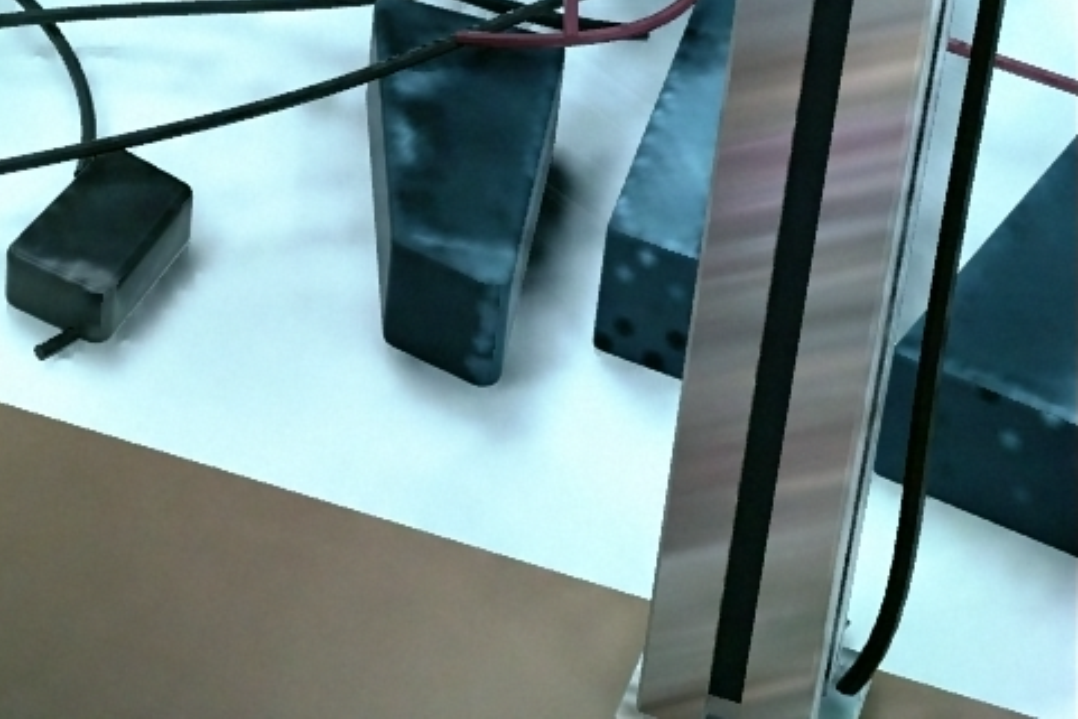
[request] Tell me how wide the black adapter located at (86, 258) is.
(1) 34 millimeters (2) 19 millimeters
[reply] (1)
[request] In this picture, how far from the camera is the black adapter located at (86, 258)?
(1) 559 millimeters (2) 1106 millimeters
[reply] (2)
